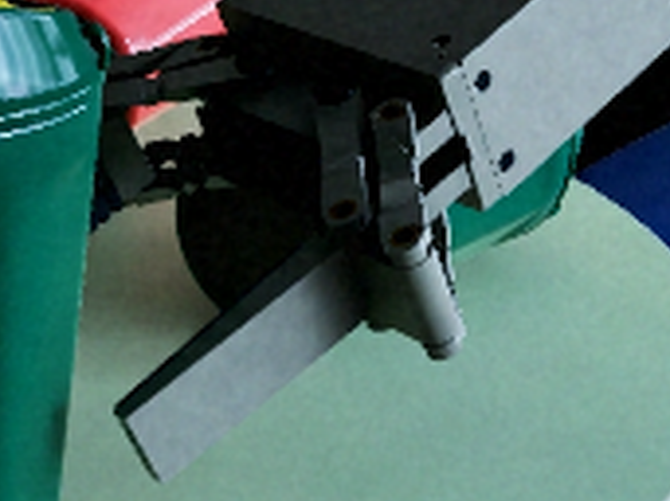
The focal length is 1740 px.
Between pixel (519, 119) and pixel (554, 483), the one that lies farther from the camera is pixel (554, 483).
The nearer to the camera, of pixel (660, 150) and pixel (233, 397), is pixel (233, 397).
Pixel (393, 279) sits 0.36 metres from the camera.
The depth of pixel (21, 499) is 0.35 metres.
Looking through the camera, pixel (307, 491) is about 0.45 metres away.
